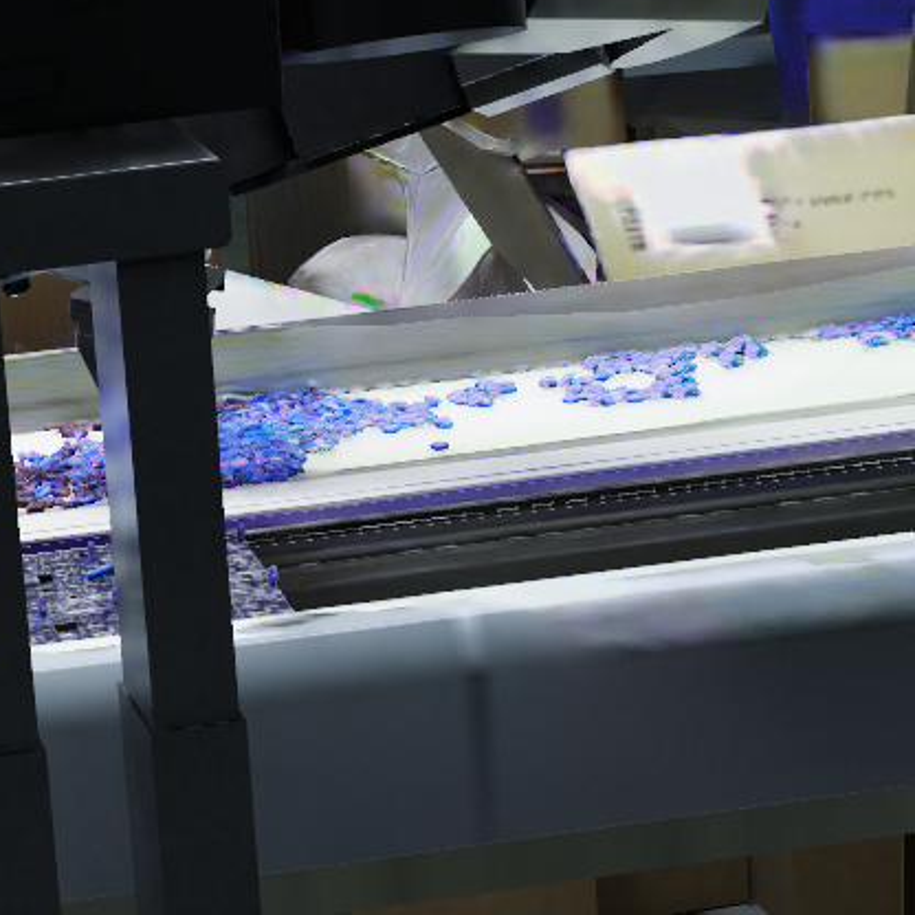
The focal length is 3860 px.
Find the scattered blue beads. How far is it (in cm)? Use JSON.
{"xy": [599, 397], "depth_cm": 240.6}
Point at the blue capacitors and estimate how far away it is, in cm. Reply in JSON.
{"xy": [869, 335], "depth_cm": 248.6}
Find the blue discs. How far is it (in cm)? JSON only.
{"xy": [636, 361], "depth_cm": 248.4}
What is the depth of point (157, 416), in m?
1.729
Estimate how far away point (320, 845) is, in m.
2.051
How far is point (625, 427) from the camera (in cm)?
236.3
